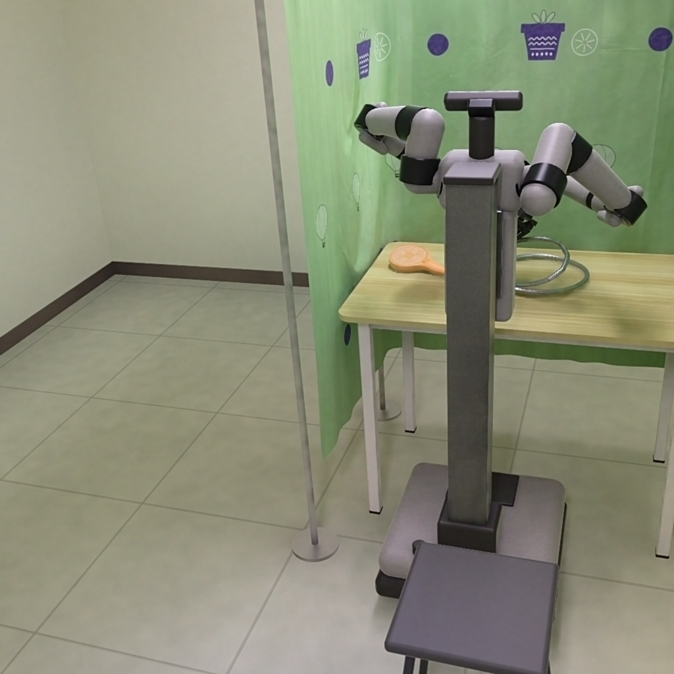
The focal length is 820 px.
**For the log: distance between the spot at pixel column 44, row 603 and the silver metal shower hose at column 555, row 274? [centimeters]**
Around 178 centimetres.

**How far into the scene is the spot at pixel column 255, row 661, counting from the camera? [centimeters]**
Around 219 centimetres.

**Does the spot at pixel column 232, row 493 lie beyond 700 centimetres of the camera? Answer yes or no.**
No.

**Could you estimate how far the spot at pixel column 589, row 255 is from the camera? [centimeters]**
Around 263 centimetres.

